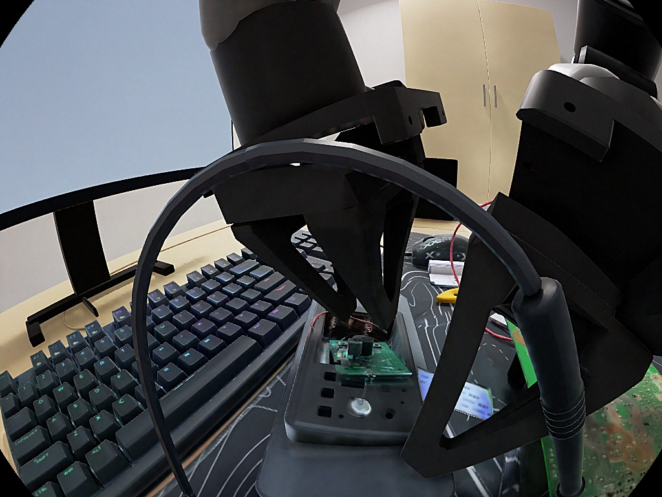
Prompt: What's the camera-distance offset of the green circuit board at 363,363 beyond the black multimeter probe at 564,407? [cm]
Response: Taking the black multimeter probe at 564,407 as the reference, the green circuit board at 363,363 is farther away by 9.8cm.

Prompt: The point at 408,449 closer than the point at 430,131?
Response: yep

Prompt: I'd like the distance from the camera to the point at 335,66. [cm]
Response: By my estimate, the point at 335,66 is 7.5cm from the camera.

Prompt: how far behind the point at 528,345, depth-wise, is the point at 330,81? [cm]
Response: The front-to-back separation from the point at 528,345 back to the point at 330,81 is 5.1cm.

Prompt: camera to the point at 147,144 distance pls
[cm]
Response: The distance between the lens and the point at 147,144 is 27.0cm.

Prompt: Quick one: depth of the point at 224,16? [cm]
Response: The range from the camera to the point at 224,16 is 6.1cm.

